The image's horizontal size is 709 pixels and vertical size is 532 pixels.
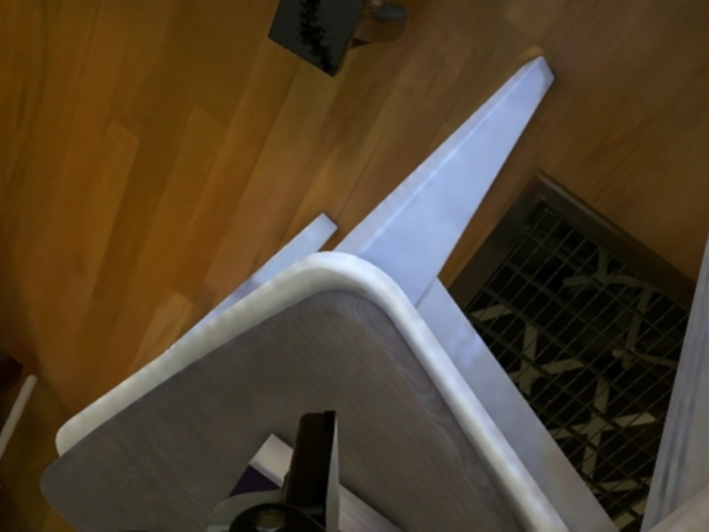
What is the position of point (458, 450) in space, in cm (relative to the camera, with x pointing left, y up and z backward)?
(-6.2, -11.0, -45.6)

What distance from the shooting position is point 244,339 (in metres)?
0.49

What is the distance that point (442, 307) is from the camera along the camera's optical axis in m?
0.52

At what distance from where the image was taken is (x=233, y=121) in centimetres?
103.5

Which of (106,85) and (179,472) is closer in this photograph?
(179,472)

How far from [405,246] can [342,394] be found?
0.353 ft

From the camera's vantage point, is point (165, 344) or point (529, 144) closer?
point (529, 144)

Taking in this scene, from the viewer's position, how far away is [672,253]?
838 millimetres

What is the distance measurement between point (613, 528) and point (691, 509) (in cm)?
37.2

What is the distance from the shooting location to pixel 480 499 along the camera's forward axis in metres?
0.46

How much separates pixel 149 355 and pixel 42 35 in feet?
1.81

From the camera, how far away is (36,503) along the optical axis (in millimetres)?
1856

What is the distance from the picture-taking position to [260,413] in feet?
1.66

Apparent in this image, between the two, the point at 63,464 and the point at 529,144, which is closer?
the point at 63,464

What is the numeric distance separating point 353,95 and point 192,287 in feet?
1.52

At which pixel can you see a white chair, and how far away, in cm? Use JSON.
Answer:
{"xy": [414, 225], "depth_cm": 52.1}

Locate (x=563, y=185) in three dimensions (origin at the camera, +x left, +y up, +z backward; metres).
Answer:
(-0.237, 0.091, -0.860)

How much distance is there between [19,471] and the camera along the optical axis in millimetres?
1815
